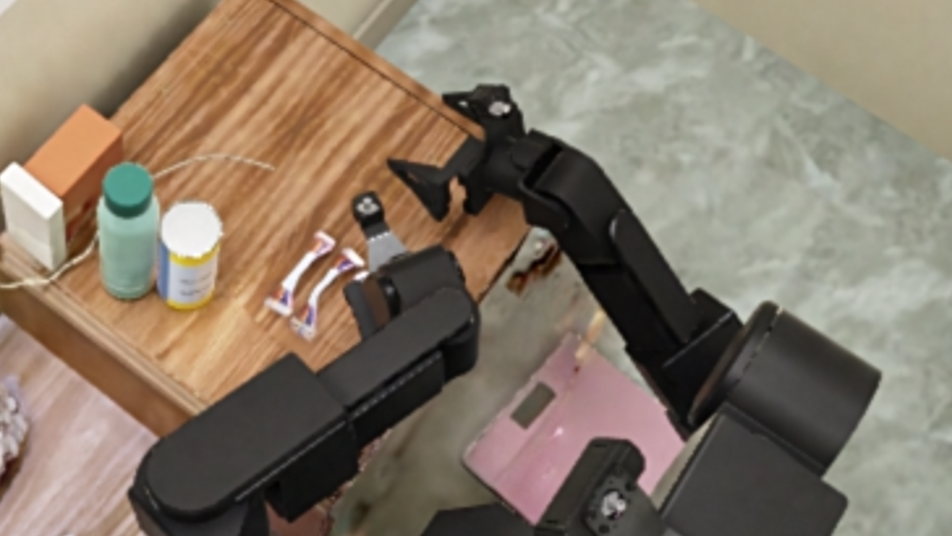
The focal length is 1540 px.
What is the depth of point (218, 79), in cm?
169.3
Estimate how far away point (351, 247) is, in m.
1.606
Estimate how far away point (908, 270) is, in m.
2.593
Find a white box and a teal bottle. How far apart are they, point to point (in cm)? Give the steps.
White box: at (27, 215), depth ≈ 148.4 cm
Teal bottle: at (132, 241), depth ≈ 143.0 cm
Gap across the image ≈ 10.9 cm
Depth gap = 148.4 - 143.0 = 5.4 cm
Total distance = √(gap across the image² + depth gap²) = √(10.9² + 5.4²) = 12.2 cm
